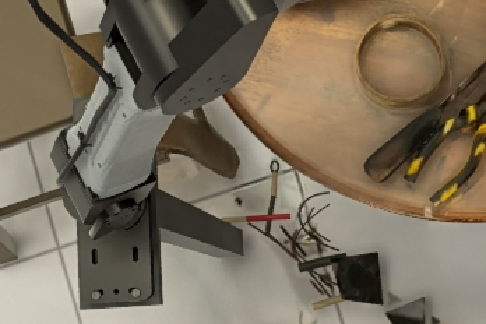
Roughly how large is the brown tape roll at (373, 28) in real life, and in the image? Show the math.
Real span ≈ 9.0 cm
Edge pixels: (400, 13), (400, 107)
Apparent span = 107 − 13 = 94 px
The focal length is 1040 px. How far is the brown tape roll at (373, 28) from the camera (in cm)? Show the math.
Depth = focal length × real span ÷ apparent span = 1040 × 9.0 ÷ 94 = 99.6 cm
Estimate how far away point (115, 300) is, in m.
1.001
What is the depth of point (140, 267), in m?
1.003
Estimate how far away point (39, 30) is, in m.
1.287
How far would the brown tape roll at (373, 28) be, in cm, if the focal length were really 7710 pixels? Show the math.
Depth = focal length × real span ÷ apparent span = 7710 × 9.0 ÷ 94 = 738.2 cm
